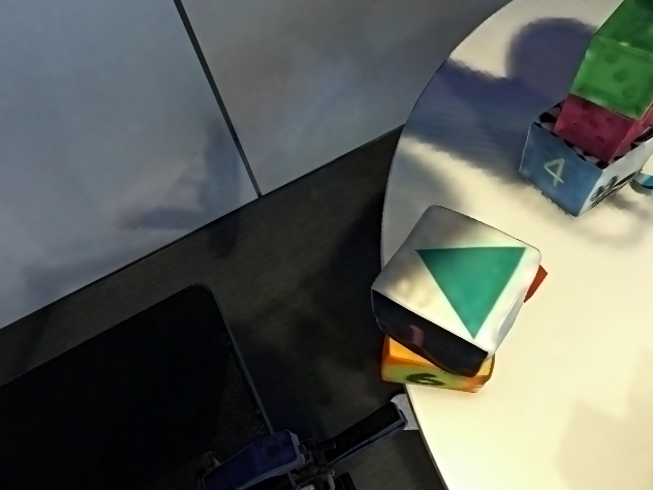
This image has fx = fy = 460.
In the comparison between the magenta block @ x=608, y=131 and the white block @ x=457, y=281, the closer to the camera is the white block.
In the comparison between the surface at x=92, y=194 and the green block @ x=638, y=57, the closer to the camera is the green block @ x=638, y=57.
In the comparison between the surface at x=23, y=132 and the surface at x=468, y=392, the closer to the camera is the surface at x=468, y=392.
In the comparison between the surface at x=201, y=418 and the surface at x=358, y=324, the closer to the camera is the surface at x=201, y=418.
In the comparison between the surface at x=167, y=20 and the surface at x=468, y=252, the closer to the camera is the surface at x=468, y=252.
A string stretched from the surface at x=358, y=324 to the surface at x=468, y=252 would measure 948 millimetres.
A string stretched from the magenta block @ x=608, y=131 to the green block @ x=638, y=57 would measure 72 millimetres.
